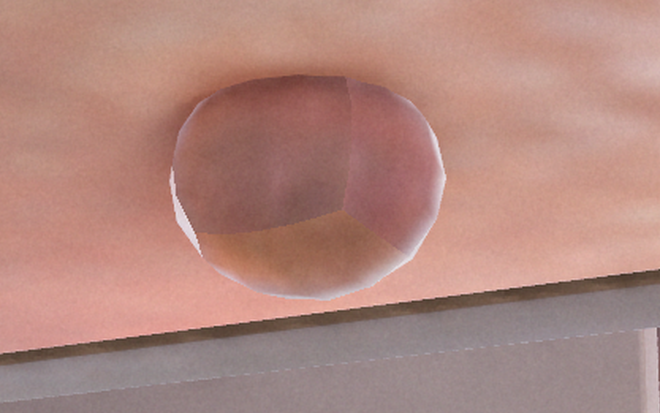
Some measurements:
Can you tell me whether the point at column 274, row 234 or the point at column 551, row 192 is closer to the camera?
The point at column 274, row 234.
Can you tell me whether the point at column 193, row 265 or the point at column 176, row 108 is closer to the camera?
The point at column 176, row 108.
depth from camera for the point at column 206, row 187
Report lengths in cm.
Roughly 19.8 cm.
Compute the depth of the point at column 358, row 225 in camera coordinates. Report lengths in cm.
Roughly 19.6 cm.
